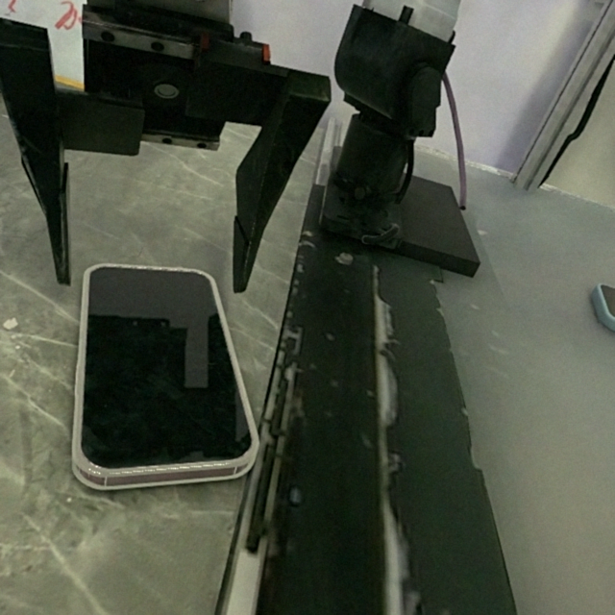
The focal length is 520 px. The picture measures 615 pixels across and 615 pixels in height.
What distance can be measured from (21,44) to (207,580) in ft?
0.69

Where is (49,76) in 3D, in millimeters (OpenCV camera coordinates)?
(-103, -92, 208)

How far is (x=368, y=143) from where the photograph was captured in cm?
45.6

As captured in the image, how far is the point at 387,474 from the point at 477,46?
2.129 ft

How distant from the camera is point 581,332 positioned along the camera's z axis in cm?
42.8

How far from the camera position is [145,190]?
422 millimetres

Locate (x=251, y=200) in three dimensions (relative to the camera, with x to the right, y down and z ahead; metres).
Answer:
(-0.031, -0.060, 0.290)

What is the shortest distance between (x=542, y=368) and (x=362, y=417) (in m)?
0.16

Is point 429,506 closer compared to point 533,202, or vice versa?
point 429,506

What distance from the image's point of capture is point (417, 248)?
43.9 cm

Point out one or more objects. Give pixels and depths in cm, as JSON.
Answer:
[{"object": "black phone", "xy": [150, 384], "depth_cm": 24.1}]

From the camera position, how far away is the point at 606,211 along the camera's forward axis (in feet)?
2.53

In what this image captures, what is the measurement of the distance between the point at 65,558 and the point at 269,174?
19.1cm

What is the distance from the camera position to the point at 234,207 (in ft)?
1.45

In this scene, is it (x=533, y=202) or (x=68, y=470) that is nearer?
(x=68, y=470)

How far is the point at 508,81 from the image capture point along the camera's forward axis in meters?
0.72

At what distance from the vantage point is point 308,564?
0.20 meters

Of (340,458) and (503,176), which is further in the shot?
(503,176)
